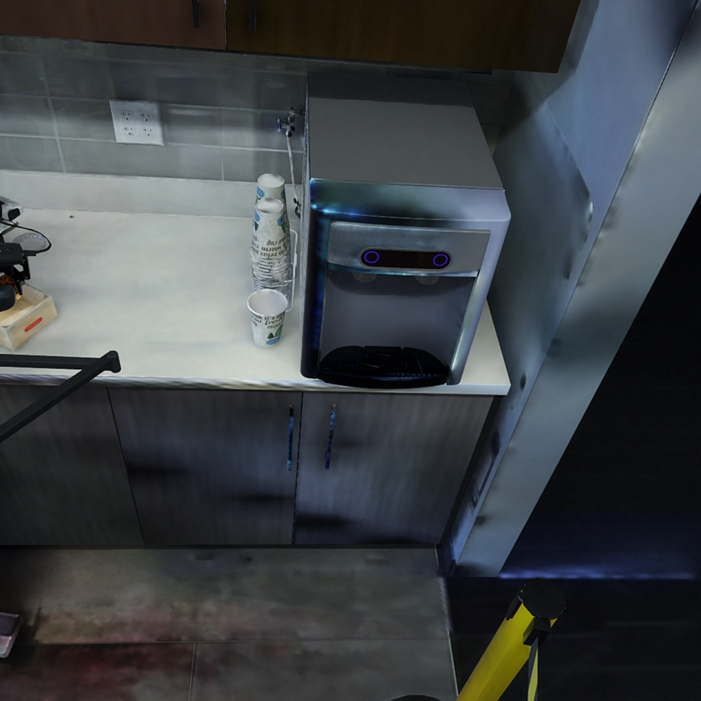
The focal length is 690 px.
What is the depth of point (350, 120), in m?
1.436
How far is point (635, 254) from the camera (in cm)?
125.6
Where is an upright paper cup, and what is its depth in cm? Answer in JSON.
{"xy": [264, 316], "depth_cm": 149.4}
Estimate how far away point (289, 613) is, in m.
2.031
